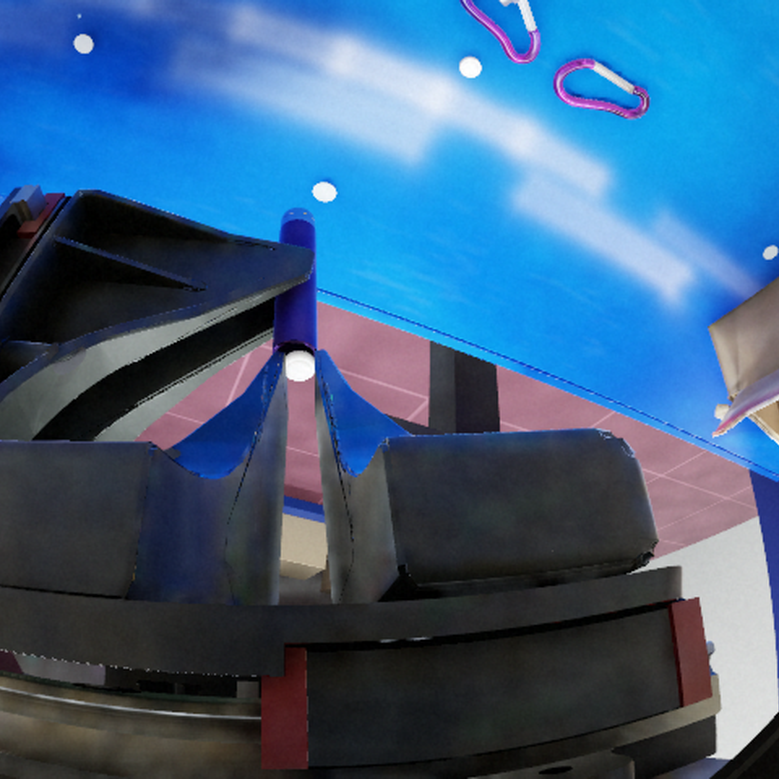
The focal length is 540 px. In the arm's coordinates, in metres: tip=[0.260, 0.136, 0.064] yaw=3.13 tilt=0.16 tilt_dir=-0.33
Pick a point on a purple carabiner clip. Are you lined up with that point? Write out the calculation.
Purple carabiner clip: pixel (559, 88)
Where the gripper would land: (344, 111)
Gap right in the picture ≈ 0.092 m
Gap up in the picture ≈ 0.027 m
Picture right, in the arm's axes = (cos(yaw), sin(yaw)) = (cos(3.13), sin(3.13)) = (-1.000, 0.012)
Picture up, in the arm's axes = (-sin(yaw), cos(yaw)) = (-0.012, -1.000)
Move = gap right × picture right + gap up × picture up = 0.092 × (-1.000, 0.012) + 0.027 × (-0.012, -1.000) = (-0.092, -0.026) m
Goal = tip + move = (0.260, 0.136) + (-0.092, -0.026) = (0.168, 0.110) m
Length of the move = √((-0.092)² + (-0.026)²) = 0.096 m
Lined up (within 0.02 m)? 0.096 ≥ 0.02, so no
